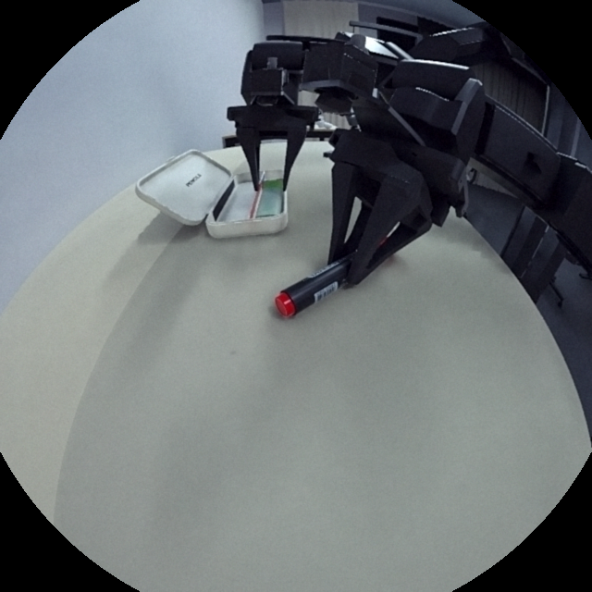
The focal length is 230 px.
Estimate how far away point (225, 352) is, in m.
0.13
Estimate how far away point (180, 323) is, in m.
0.15
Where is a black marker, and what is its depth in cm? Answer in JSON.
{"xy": [331, 282], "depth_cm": 15.3}
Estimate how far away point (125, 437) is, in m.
0.09
